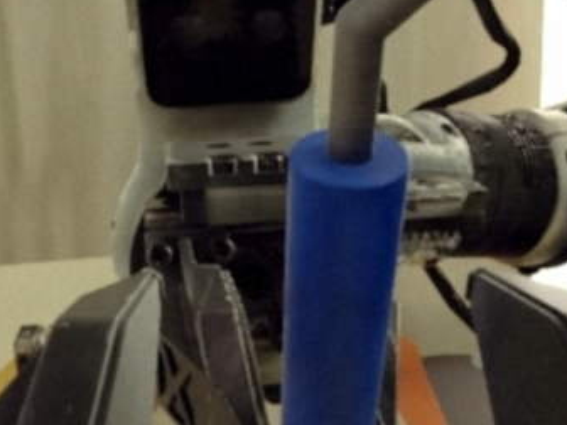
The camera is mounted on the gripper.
Taking depth into account, pixel <12, 363> and the hook near <338, 314> are 35.7 cm apart.
Measured in 3D, the distance from pixel <169, 412> to pixel <97, 417> is 7.7 cm.
The estimated depth of the hook near <338, 314> from the camera is 9.0 cm.
The vector from pixel <78, 415> to pixel <120, 242> has a length of 14.8 cm.
From the viewpoint of this photo, pixel <12, 363> is 40.7 cm away.
From the viewpoint, pixel <476, 388> is farther than pixel <120, 242> by approximately 172.9 cm.
